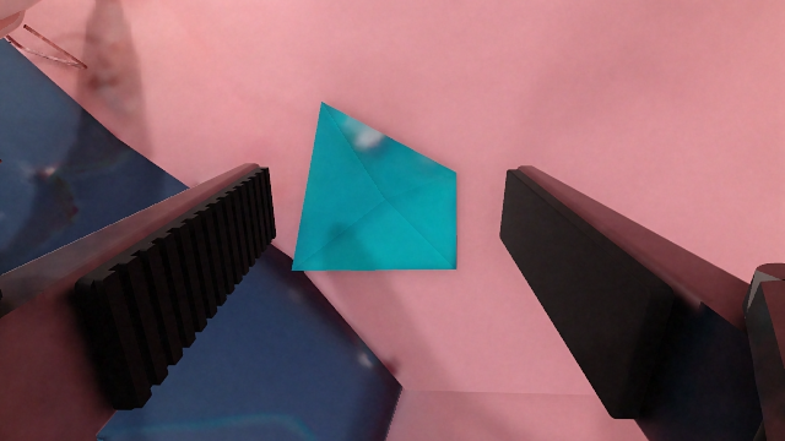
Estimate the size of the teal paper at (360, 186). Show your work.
Actual size ≈ 5.5 cm
Edge pixels: (306, 186), (455, 186)
Apparent size = 455 - 306 = 149 px
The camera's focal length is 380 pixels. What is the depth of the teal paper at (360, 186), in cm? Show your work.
Distance = focal length * actual size / apparent size = 380 * 5.5 / 149 = 14.0 cm
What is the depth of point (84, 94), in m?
0.15
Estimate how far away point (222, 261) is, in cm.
7.7
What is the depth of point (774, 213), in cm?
13.4
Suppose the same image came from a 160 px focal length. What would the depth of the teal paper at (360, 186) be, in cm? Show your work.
Distance = focal length * actual size / apparent size = 160 * 5.5 / 149 = 5.9 cm
